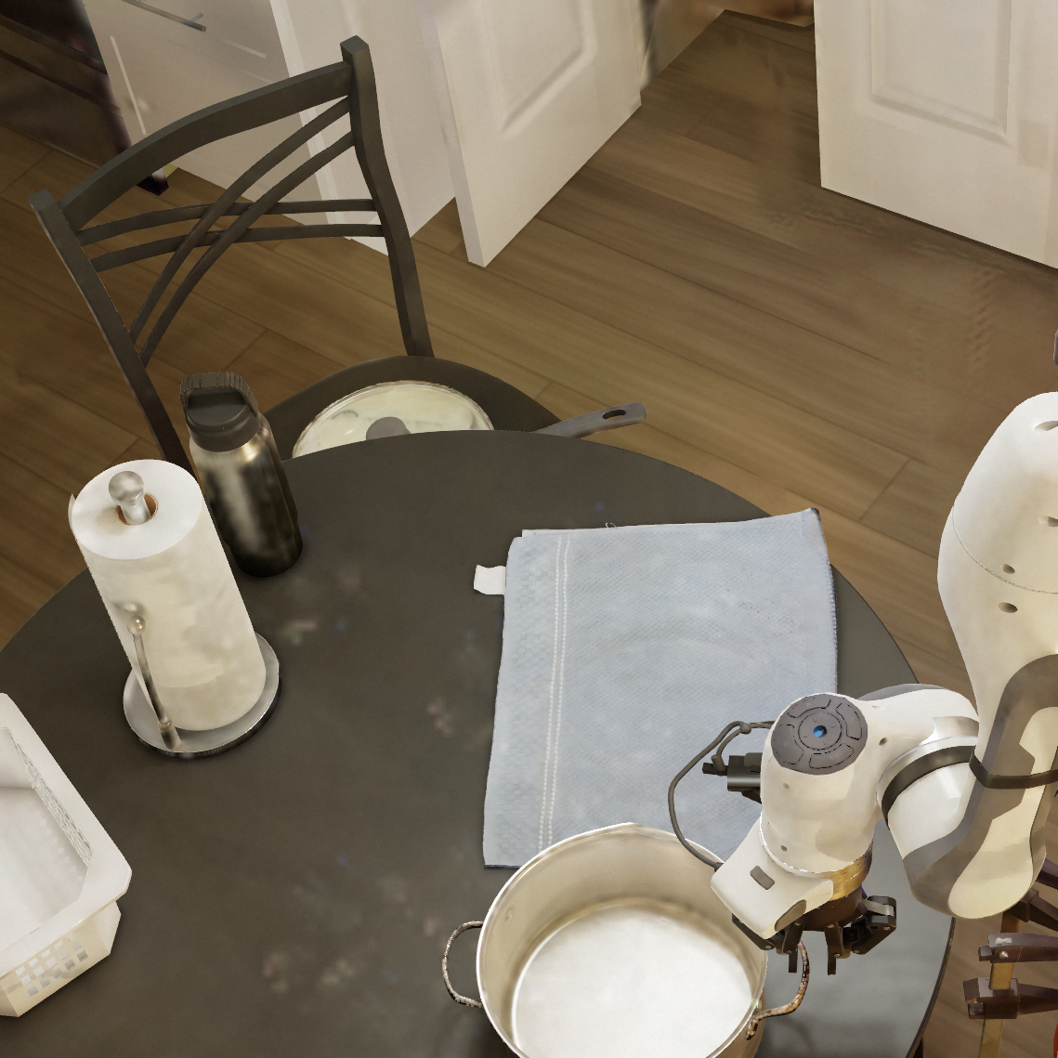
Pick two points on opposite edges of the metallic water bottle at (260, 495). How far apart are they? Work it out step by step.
True size ≈ 8.6 cm
Edges: (212, 512), (289, 486)
Apparent size = √((289 - 212)² + (512 - 486)²) = 81 px
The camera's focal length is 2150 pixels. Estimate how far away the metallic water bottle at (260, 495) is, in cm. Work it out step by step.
Depth = focal length × true size / apparent size = 2150 × 8.6 / 81 = 228.3 cm
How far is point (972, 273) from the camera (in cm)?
353.6
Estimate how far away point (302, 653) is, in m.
2.279
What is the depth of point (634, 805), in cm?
208.5
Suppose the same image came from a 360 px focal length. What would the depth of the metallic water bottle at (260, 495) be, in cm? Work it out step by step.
Depth = focal length × true size / apparent size = 360 × 8.6 / 81 = 38.2 cm
